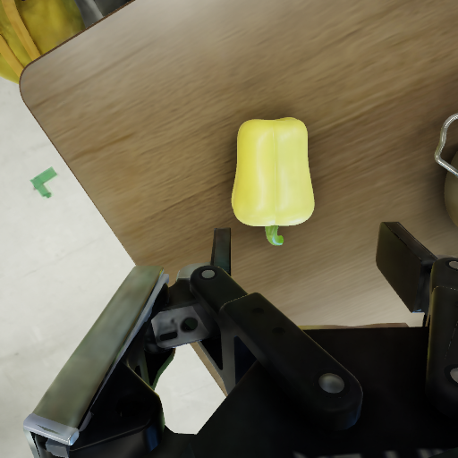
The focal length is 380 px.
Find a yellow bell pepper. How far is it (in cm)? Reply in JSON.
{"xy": [271, 160], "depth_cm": 19.0}
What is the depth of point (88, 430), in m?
0.07
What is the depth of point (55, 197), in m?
0.98
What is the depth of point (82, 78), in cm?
20.9
